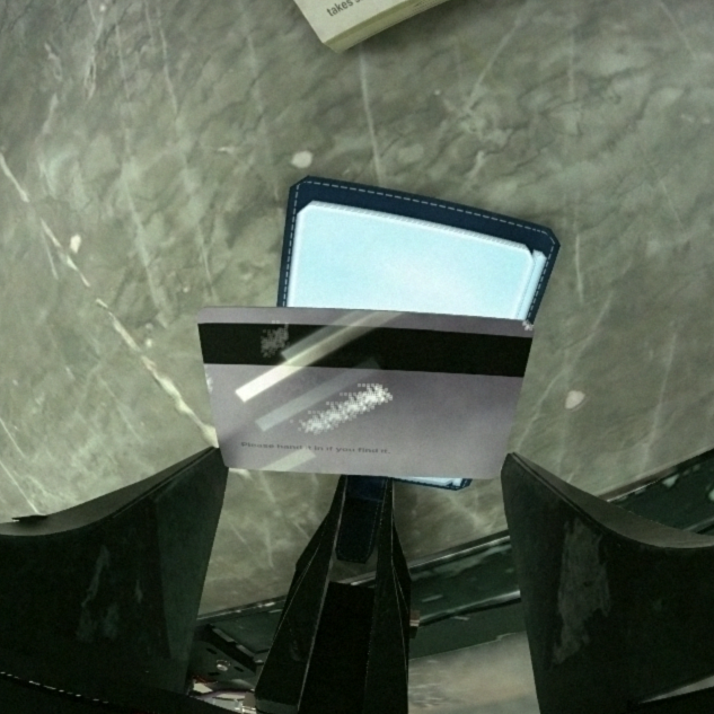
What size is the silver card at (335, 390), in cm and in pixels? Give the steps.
True span ≈ 8.6 cm
Endpoints: (207, 385), (518, 398)
Span in pixels = √((518 - 207)² + (398 - 385)²) = 311 px
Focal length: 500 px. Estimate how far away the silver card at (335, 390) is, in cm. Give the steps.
Depth = focal length · true span / span in pixels = 500 · 8.6 / 311 = 13.8 cm
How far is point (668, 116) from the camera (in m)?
0.145
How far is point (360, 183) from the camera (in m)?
0.171
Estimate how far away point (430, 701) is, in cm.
43.8
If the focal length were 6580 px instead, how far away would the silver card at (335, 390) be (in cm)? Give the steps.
Depth = focal length · true span / span in pixels = 6580 · 8.6 / 311 = 182.0 cm
